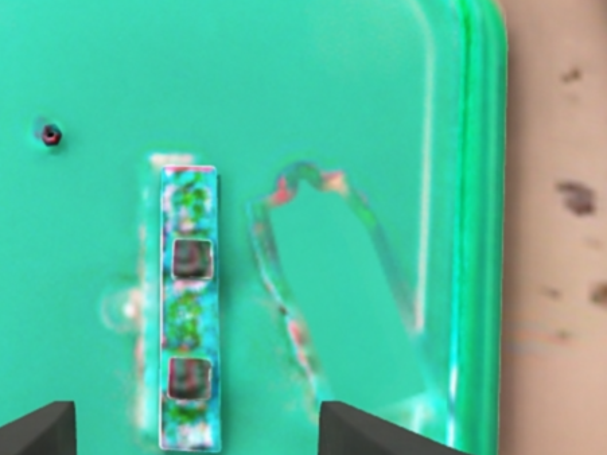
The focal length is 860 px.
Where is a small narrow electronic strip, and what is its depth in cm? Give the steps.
Location: (190, 405)
Opposite edges: (189, 165), (189, 450)
Size in the image = 450 - 165 = 285 px
True size ≈ 5.6 cm
Depth = focal length * true size / size in the image = 860 * 5.6 / 285 = 16.9 cm
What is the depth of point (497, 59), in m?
0.186
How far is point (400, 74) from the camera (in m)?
0.191
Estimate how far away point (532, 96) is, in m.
0.196
